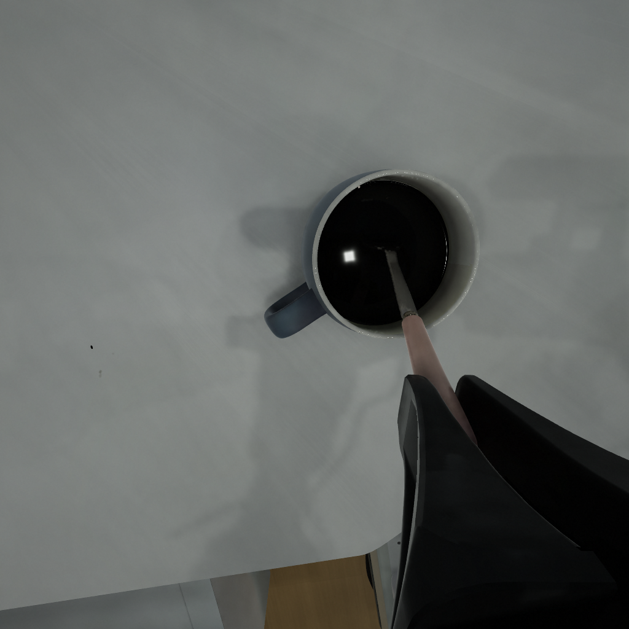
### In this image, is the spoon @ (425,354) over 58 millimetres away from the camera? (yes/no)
yes

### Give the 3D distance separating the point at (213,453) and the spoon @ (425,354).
219 millimetres

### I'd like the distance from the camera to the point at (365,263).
195 millimetres

